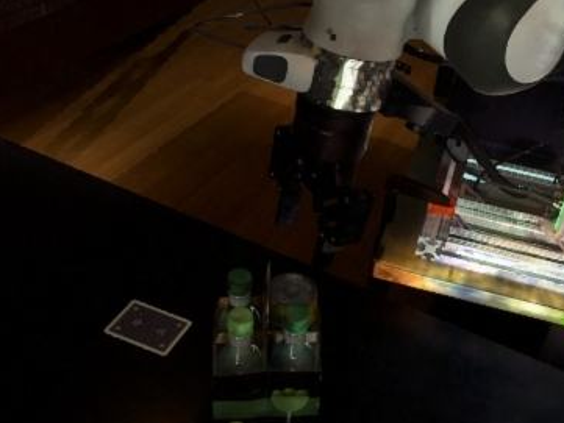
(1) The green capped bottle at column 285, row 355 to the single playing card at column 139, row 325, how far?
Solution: In the real scene, the green capped bottle at column 285, row 355 and the single playing card at column 139, row 325 are separated by 252 millimetres, point to point.
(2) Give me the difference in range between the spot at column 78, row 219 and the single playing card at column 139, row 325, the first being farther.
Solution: The spot at column 78, row 219 is more remote from the camera than the single playing card at column 139, row 325 by 164 millimetres.
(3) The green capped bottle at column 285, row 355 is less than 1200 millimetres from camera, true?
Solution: yes
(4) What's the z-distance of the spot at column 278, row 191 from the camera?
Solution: The scene depth at the spot at column 278, row 191 is 729 millimetres.
